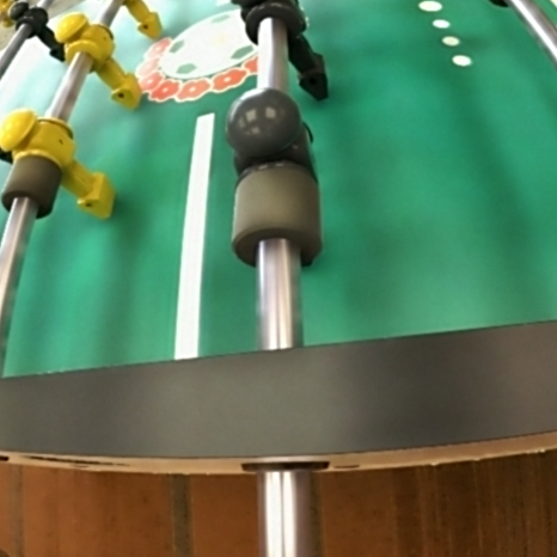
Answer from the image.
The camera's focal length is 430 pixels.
how about the foosball stick seen at x=263, y=124, is it farther than 0.073 m from the camera
Answer yes or no. yes
Quick one: the spot at pixel x=450, y=350 nearer the lens than the spot at pixel x=59, y=222? Answer yes or no. yes
Say the depth of the spot at pixel x=433, y=275. around 0.214 m
Depth of the spot at pixel x=263, y=93 from the viewer? around 0.143 m
How far off is the spot at pixel x=243, y=398 from whoever took this picture? around 0.098 m
Now find how far the foosball stick seen at x=263, y=124 is from the spot at pixel x=243, y=398. around 0.091 m
Check whether the distance from the camera to the spot at pixel x=132, y=528 is below 0.6 m. Answer yes or no. no
